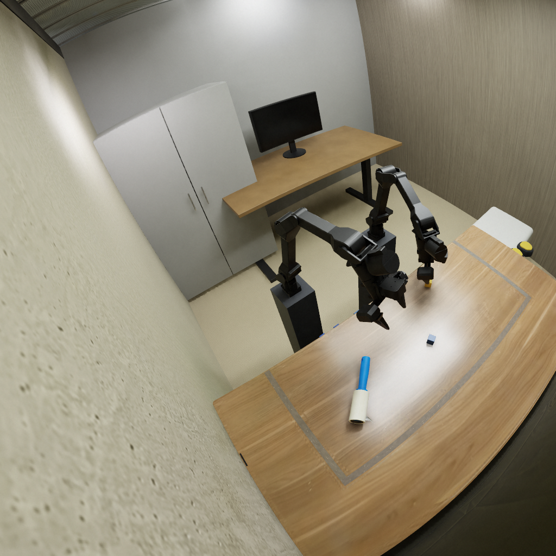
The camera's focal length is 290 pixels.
Range to the white cylinder at (357, 399)? Give it in centimetres. Number only.
78.4
What depth does the camera see the spot at (392, 425) at? Give it in centimetres. Number only.
73.9
Estimate depth: the spot at (103, 418). Give it in centimetres. Number only.
28.9
which one is more distant the spot at (139, 372) or the spot at (168, 385)
spot at (168, 385)
What distance separates the spot at (492, 501) from the camera? Give it in centimetres. Number only.
37.4
